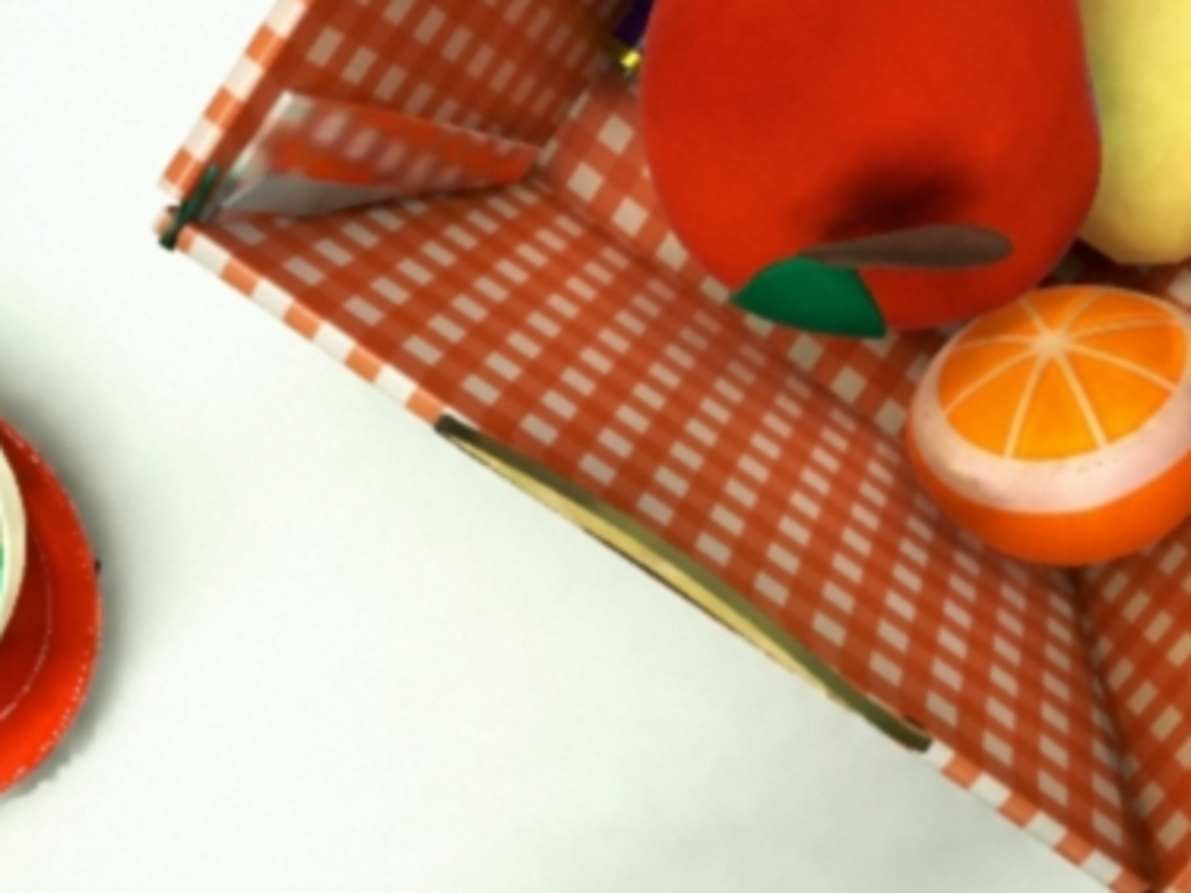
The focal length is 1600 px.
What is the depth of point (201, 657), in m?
0.34
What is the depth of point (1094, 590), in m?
0.30
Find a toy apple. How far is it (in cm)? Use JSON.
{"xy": [936, 134], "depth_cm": 23.2}
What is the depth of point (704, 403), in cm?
27.7
